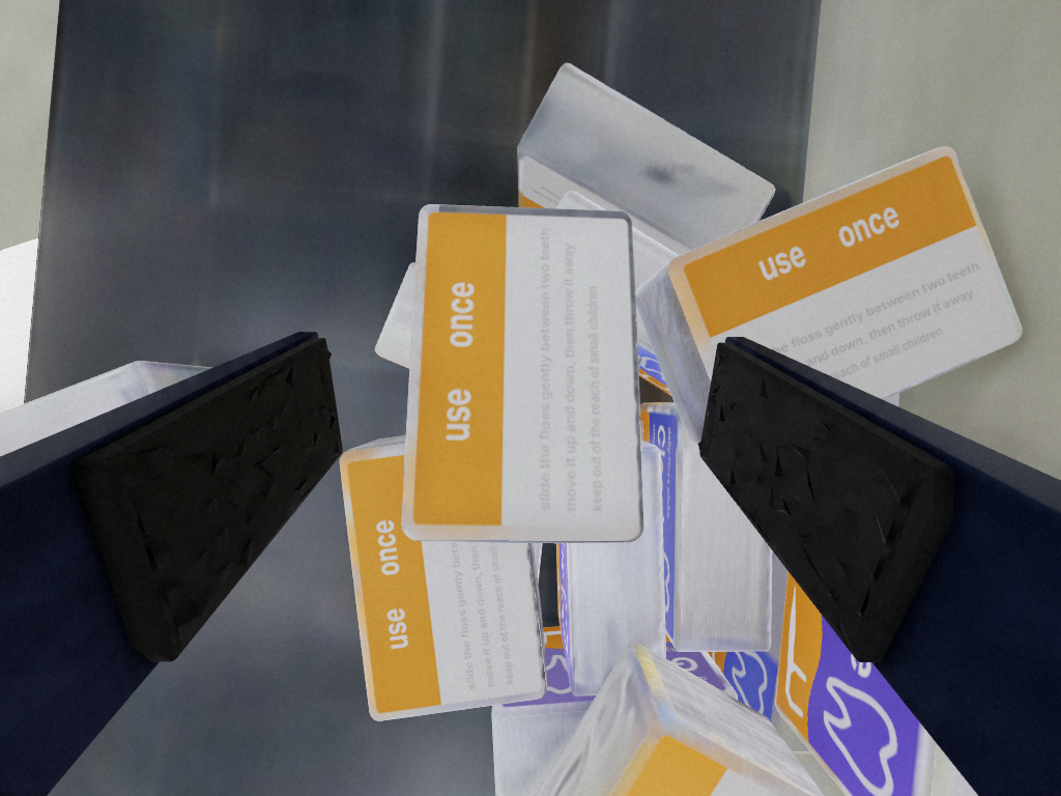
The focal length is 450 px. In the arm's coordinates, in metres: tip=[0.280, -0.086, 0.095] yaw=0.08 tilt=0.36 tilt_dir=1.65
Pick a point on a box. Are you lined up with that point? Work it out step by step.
Box: pixel (518, 404)
Spot straight below the gripper: (522, 398)
Gap right in the image ~ 0.000 m
Gap up in the image ~ -0.001 m
Image right, in the arm's axes = (cos(yaw), sin(yaw)) = (cos(0.08), sin(0.08)) = (0.997, 0.080)
Image up, in the arm's axes = (-sin(yaw), cos(yaw)) = (-0.080, 0.997)
Move = gap right * image right + gap up * image up = 0.000 * (0.997, 0.080) + (-0.001) * (-0.080, 0.997) = (0.000, -0.001) m
New position = tip + move = (0.280, -0.086) + (0.000, -0.001) = (0.280, -0.087) m
Distance to move = sqrt(0.000**2 + (-0.001)**2) = 0.001 m
Lined up (within 0.02 m)? 0.001 < 0.02, so yes
